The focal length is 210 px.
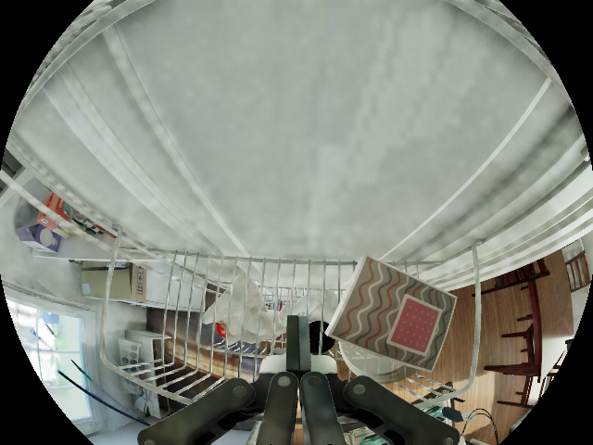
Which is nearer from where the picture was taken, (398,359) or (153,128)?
(153,128)

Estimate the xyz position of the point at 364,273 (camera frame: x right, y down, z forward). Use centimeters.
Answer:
(4.9, 3.7, 13.9)

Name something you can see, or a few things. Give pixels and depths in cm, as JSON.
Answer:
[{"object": "patterned box", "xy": [383, 328], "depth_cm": 12.2}, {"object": "white door", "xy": [310, 159], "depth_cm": 7.3}]

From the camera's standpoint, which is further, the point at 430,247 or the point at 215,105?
the point at 430,247

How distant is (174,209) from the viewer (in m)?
0.124

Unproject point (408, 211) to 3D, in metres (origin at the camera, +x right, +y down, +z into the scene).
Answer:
(0.061, -0.006, 0.103)

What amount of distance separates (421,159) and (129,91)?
10.9 centimetres

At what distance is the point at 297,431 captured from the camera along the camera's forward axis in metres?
1.033

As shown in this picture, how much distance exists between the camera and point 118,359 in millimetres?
905

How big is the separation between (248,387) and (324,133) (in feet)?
0.328

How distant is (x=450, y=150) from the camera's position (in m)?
0.059

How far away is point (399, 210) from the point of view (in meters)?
0.102

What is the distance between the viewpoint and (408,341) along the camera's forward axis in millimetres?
117

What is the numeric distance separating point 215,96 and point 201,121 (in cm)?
1.2

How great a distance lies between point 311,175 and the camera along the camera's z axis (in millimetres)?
81

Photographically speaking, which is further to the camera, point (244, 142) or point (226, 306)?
point (226, 306)

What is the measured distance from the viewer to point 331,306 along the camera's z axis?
0.838ft

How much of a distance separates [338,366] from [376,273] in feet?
5.210
